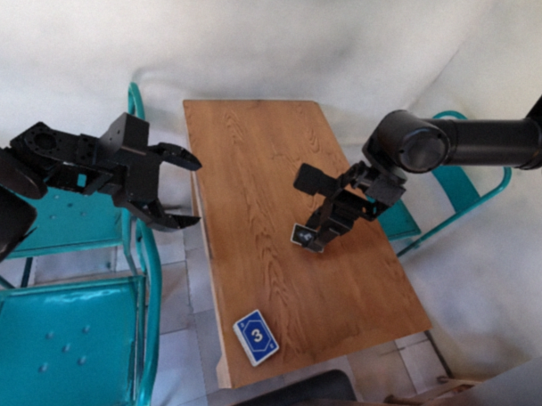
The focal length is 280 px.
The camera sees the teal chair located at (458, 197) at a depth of 40.1 in.
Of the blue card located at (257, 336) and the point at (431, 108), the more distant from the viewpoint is the point at (431, 108).
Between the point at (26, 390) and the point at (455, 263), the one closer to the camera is the point at (26, 390).
